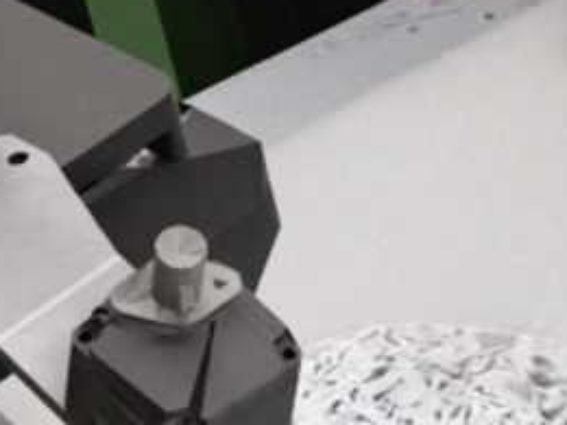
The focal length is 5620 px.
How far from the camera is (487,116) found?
46.65 inches

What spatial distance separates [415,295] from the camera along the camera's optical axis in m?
1.139

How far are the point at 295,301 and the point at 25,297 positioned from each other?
1.010 ft

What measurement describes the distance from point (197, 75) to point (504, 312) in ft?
2.041

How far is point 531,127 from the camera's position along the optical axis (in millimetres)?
1178

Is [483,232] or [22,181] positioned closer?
[22,181]

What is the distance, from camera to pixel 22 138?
882 millimetres

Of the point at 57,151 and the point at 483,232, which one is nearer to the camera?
the point at 57,151

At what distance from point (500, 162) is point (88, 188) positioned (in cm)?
29.4

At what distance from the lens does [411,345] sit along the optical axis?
3.684 feet

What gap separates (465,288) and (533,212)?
27 millimetres

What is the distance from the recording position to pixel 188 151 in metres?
0.896

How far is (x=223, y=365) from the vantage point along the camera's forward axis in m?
0.810

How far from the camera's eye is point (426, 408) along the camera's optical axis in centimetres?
109.3

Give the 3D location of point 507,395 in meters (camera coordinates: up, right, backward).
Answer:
(-0.036, 0.043, -1.093)

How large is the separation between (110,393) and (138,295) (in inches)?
0.58

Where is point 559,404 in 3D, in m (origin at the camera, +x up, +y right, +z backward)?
(-0.037, 0.054, -1.094)

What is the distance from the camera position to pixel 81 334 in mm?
815

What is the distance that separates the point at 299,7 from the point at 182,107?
0.762m

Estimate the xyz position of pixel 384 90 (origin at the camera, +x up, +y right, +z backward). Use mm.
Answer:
(26, 22, -1201)
